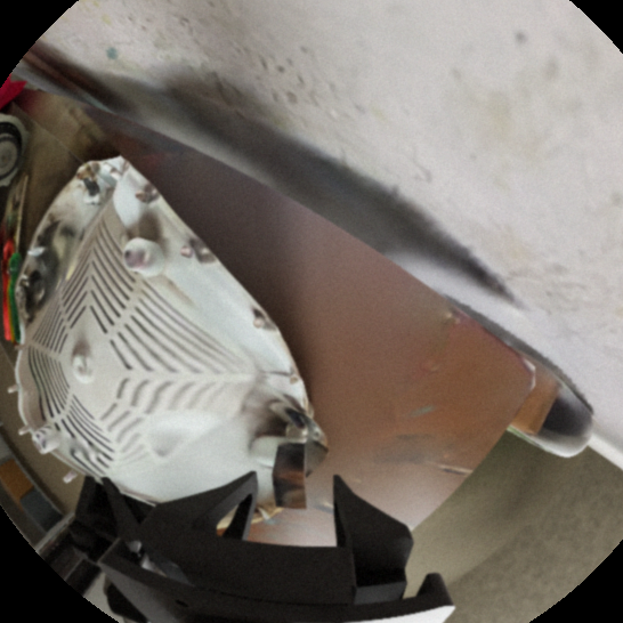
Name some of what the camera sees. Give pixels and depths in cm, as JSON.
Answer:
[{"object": "small rectangular block", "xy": [285, 483], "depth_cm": 12.5}, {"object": "white slotted plastic cover", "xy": [137, 345], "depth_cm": 13.6}]

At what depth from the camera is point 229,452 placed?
16.7 cm

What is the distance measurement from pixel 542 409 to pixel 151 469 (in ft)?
1.37

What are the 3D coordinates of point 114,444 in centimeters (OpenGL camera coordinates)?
(-14.6, -10.0, -14.2)

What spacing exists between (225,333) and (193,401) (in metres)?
0.06

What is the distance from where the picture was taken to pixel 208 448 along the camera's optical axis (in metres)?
0.16

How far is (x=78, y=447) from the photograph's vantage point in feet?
0.43

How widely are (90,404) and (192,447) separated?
80 mm

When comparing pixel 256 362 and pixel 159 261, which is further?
pixel 256 362

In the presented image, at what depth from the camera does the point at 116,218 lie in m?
0.12

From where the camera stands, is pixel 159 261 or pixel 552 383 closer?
pixel 159 261

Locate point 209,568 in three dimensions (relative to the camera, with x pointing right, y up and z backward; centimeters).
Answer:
(-3.1, -7.6, -4.8)

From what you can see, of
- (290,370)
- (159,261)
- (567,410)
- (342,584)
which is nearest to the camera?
(342,584)

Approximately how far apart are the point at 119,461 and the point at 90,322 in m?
0.11

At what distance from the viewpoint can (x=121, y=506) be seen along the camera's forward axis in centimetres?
13.6

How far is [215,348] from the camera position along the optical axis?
14.6 cm

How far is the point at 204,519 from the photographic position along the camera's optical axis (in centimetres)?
7.0

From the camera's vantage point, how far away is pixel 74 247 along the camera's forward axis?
0.16 meters
